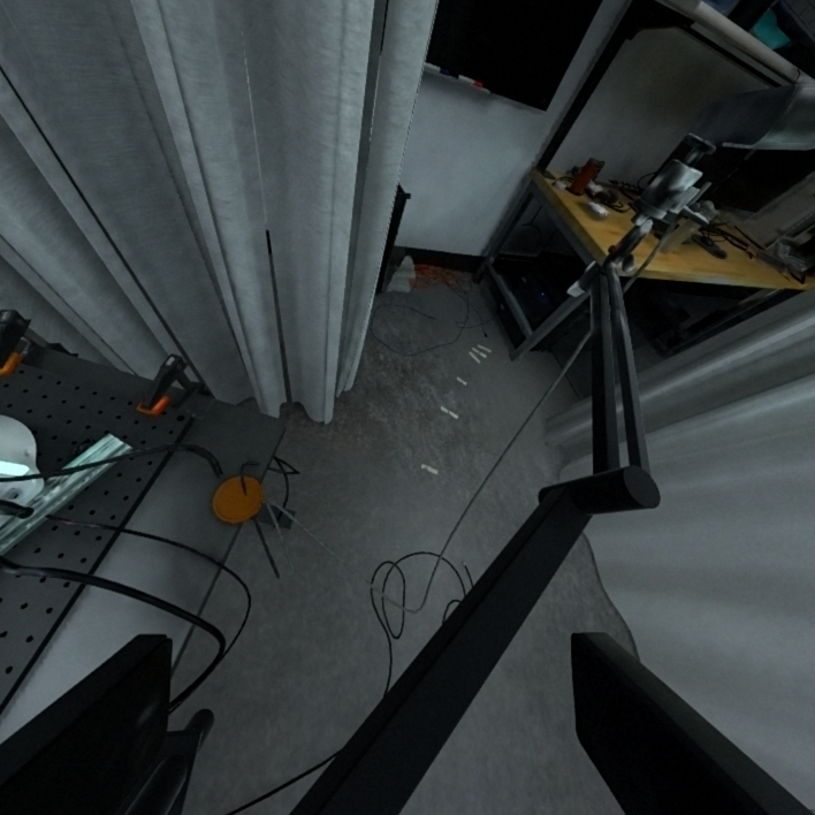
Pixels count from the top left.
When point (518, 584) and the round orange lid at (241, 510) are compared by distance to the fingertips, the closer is point (518, 584).
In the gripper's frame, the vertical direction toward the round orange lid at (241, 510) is down.
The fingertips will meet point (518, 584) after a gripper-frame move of 8.1 centimetres to the right, 3.6 centimetres down and 9.4 centimetres forward.
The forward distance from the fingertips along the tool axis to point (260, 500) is 34.6 centimetres.
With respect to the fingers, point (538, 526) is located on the right.
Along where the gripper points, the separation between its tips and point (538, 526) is 11.1 centimetres.
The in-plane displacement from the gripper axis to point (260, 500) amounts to 19.1 centimetres to the left and 4.6 centimetres down.
